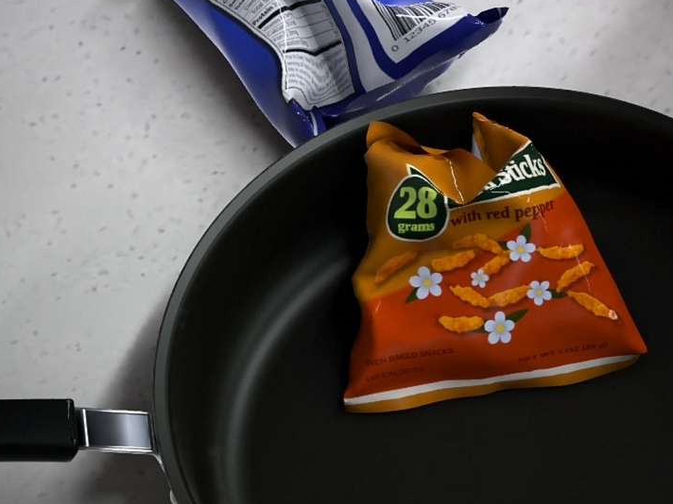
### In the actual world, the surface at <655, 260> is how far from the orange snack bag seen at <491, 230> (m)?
0.09

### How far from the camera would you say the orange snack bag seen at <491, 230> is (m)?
1.44

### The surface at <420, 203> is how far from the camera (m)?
1.44

